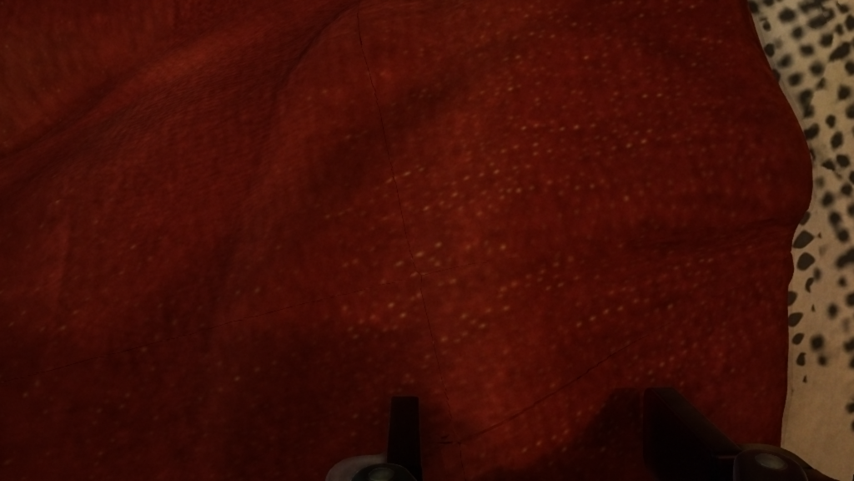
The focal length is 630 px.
Relative to my fingers, the spot at (x=817, y=265) is on my right.
Horizontally, the spot at (x=803, y=340) is offset from the gripper to the right.
The approach depth from the fingertips to the spot at (x=821, y=17) is about 5.8 cm.
The side-to-side move that centers the gripper on the spot at (x=821, y=17) is 10.4 cm to the right.
In the gripper's camera frame, the direction toward the spot at (x=821, y=17) is up.
Along the gripper's pointing direction, the spot at (x=803, y=340) lies ahead of the fingertips by 4.0 cm.
